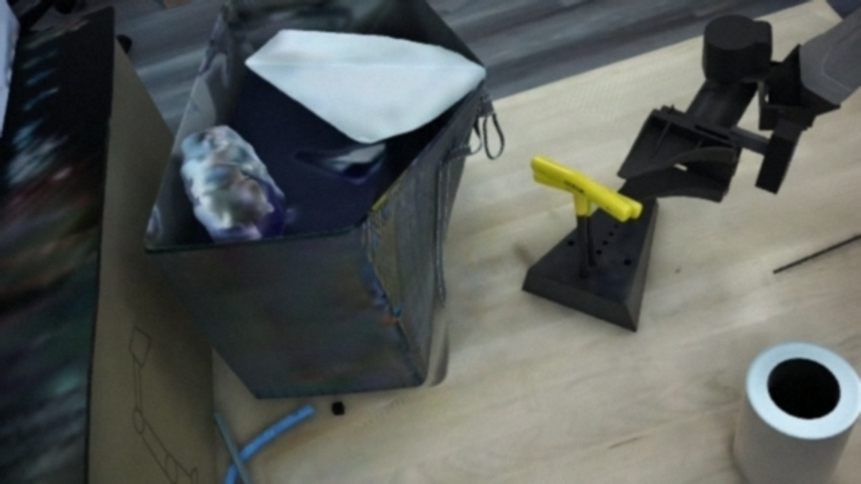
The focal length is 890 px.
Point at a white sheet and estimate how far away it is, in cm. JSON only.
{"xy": [420, 89], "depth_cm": 95.0}
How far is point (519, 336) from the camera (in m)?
1.089
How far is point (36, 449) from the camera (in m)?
0.724
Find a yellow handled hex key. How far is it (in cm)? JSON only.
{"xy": [579, 180], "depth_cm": 93.8}
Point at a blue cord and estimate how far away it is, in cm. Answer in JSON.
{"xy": [267, 434], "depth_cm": 106.0}
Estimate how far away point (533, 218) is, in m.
1.195
